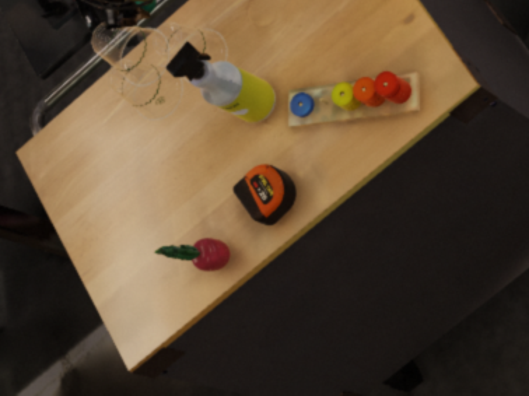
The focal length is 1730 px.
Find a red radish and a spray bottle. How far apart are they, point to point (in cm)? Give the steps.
Red radish: at (205, 253), depth ≈ 262.7 cm
Spray bottle: at (237, 98), depth ≈ 261.0 cm
Offset in the image plane ≈ 24.1 cm
Depth offset = 262.7 − 261.0 = 1.7 cm
Total distance = √(offset in the image plane² + depth offset²) = √(24.1² + 1.7²) = 24.2 cm
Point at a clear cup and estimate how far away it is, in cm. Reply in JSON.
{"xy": [125, 46], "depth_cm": 262.0}
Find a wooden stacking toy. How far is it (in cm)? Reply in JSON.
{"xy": [332, 115], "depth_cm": 263.1}
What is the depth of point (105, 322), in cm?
274.6
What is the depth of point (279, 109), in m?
2.694
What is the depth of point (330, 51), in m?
2.677
